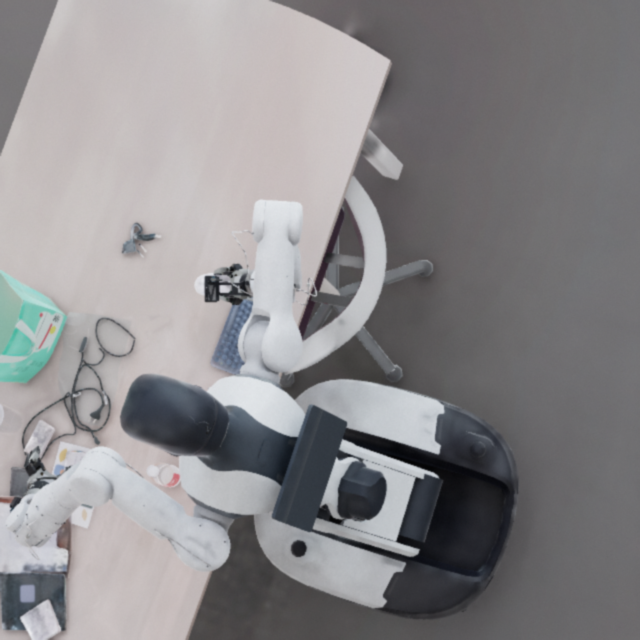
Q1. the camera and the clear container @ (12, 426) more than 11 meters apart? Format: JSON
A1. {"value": false}

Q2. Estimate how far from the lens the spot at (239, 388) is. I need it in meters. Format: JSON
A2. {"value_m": 3.74}

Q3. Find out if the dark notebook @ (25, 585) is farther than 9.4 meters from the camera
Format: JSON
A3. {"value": false}

